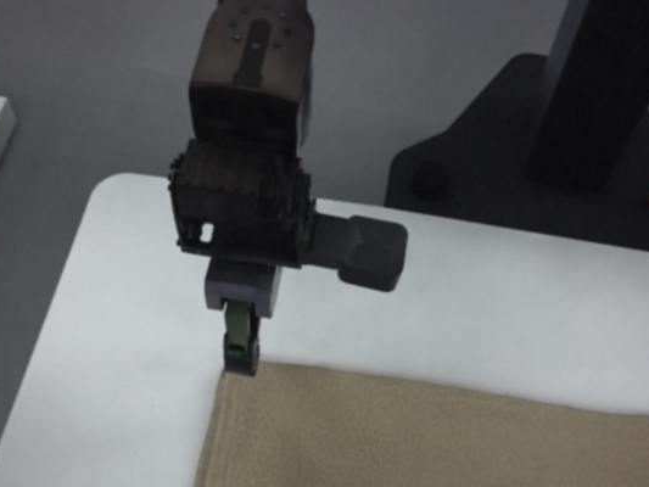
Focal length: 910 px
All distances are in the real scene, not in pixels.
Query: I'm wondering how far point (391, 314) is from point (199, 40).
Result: About 1.39m, straight-line.
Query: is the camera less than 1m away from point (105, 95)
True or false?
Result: False.
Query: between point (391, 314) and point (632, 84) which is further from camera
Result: Point (632, 84) is more distant.
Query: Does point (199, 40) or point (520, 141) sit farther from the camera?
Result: Point (199, 40) is the farther one.
